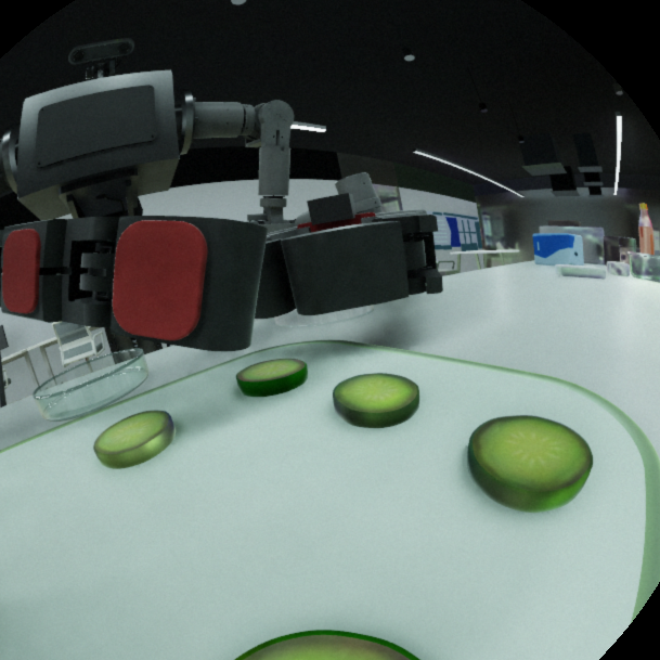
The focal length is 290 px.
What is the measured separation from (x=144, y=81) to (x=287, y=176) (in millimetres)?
400

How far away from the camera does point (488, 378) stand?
10.3cm

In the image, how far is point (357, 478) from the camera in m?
0.06

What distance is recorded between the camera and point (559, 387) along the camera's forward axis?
8.5 cm

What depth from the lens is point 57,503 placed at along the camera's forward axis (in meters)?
0.05

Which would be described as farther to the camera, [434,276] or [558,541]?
[434,276]

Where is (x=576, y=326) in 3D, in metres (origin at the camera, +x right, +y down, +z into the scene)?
(0.185, -0.008, 0.166)

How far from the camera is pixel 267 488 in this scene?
0.06 meters

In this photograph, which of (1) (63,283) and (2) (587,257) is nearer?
(1) (63,283)

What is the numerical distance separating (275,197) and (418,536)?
70.6 cm

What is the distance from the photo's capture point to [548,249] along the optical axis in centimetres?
73.1

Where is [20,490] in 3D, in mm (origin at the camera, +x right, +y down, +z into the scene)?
(-113, 56, 50)

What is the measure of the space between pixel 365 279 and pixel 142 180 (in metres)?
0.59

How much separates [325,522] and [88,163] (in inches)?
23.79

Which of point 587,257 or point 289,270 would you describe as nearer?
point 289,270

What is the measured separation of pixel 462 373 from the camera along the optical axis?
11.1 cm

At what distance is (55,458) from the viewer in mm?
72
